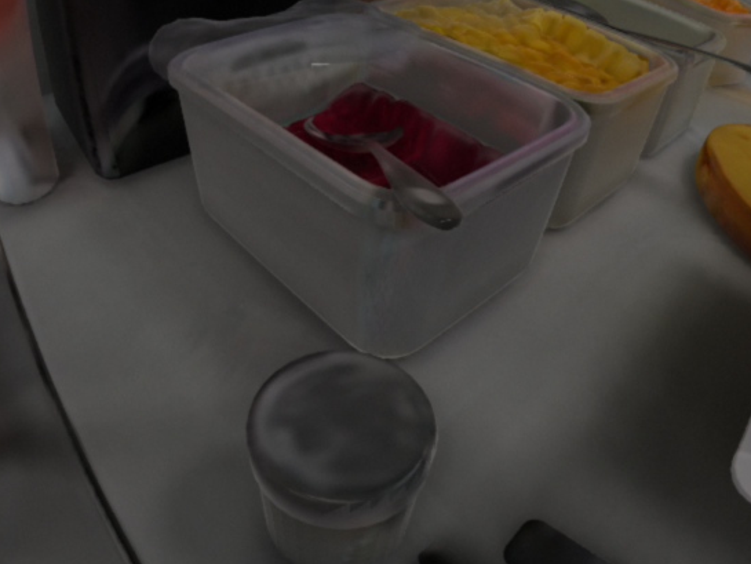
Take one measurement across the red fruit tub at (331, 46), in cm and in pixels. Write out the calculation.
Actual size: about 22.6 cm
Edge pixels: (164, 79), (533, 257)
Size in the image = sqrt((533 - 164)^2 + (257 - 79)^2) = 410 px
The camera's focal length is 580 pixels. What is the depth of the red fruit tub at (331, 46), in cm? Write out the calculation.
Depth = focal length * actual size / size in the image = 580 * 22.6 / 410 = 32.0 cm
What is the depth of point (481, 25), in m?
0.414
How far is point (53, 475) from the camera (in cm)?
23.5
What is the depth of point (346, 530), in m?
0.167
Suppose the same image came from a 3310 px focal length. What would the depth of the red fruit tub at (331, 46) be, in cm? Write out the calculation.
Depth = focal length * actual size / size in the image = 3310 * 22.6 / 410 = 182.5 cm
